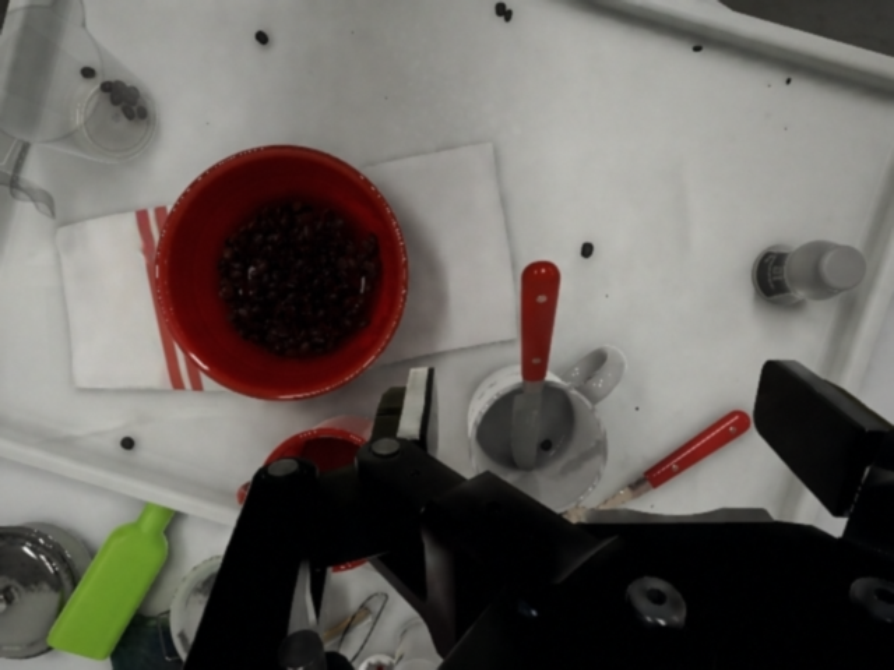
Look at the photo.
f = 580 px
How far do the arm's fingertips sit from the knife at (x=546, y=299)? Reply in plain English.
Answer:
Measured from the fingertips, the knife at (x=546, y=299) is 0.100 meters away.
In the wrist-mounted camera's frame, is an up or a down shift needed to point at the red bowl at (x=270, y=184)? Reply in plain English.
Answer:
For pointing at the red bowl at (x=270, y=184), the required shift in the wrist image is up.
What is the fingertip distance to the surface at (x=81, y=173)? Reply in plain English.
Answer:
The surface at (x=81, y=173) lies roughly 0.432 meters from the fingertips.
